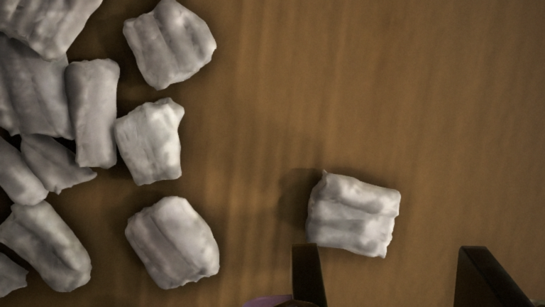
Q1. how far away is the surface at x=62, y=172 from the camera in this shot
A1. 18.8 cm

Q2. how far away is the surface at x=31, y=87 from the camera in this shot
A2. 17.7 cm

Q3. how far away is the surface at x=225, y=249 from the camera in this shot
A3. 20.4 cm

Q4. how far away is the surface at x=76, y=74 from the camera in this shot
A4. 17.6 cm

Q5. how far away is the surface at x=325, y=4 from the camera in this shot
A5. 18.3 cm

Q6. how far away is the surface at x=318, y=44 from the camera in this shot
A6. 18.6 cm

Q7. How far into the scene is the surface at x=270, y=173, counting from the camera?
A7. 19.7 cm

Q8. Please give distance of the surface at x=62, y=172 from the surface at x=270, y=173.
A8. 6.4 cm

